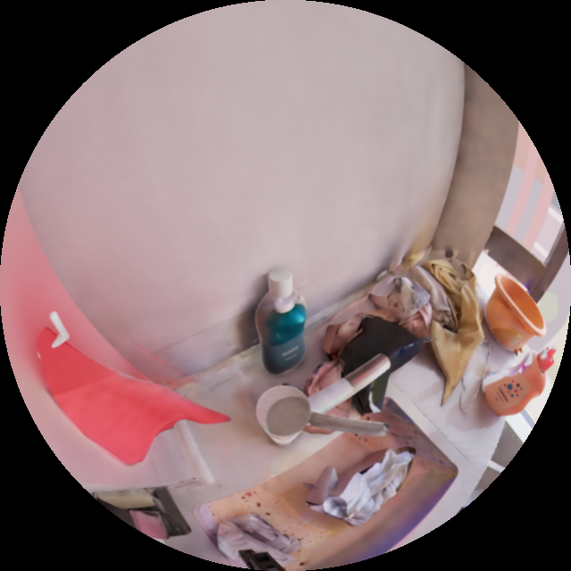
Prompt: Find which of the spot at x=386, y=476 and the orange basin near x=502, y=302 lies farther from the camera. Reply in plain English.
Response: In this photo, of the spot at x=386, y=476 and the orange basin near x=502, y=302, the more distant one is the orange basin near x=502, y=302.

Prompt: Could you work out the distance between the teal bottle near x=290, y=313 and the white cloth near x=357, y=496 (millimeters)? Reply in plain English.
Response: The 3D distance between the teal bottle near x=290, y=313 and the white cloth near x=357, y=496 comes to 382mm.

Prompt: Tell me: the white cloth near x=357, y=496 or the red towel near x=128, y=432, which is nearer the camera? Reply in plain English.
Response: Weighing the white cloth near x=357, y=496 against the red towel near x=128, y=432 for camera distance, the nearer is the red towel.

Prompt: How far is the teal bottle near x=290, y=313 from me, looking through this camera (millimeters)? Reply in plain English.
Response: The teal bottle near x=290, y=313 is at a depth of 293mm.

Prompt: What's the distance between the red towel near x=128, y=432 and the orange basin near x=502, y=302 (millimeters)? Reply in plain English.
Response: Taking depth into account, the red towel near x=128, y=432 and the orange basin near x=502, y=302 are 920mm apart.

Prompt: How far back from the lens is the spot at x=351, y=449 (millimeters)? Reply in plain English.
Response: The distance from the camera to the spot at x=351, y=449 is 342mm.

